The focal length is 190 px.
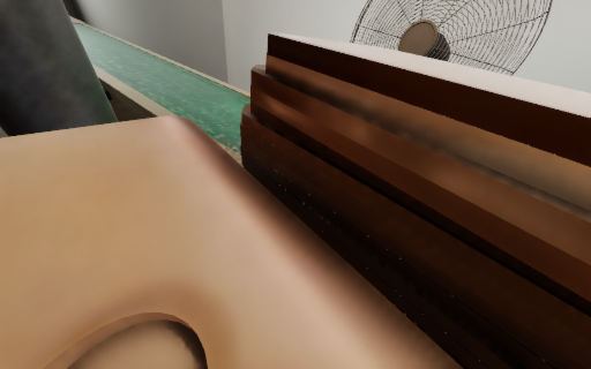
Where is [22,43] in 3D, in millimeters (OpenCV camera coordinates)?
(-383, -198, 265)

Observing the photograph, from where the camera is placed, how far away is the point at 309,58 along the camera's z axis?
0.153 feet

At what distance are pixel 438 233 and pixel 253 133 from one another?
0.205 ft

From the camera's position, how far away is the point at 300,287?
42mm

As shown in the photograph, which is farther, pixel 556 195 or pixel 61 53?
pixel 61 53

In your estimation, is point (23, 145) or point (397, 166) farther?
point (23, 145)

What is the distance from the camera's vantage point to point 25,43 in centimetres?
26.8

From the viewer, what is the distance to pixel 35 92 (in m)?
0.29

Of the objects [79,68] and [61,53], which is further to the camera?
[79,68]

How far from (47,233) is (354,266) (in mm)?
79

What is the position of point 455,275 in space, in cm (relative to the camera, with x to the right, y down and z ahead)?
(3.6, 2.0, 4.2)

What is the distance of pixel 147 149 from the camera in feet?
0.23

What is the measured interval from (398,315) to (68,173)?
0.10m

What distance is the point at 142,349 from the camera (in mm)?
34

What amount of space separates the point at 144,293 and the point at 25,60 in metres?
0.48

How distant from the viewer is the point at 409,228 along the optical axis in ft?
0.15

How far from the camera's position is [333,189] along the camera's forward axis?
5.6cm

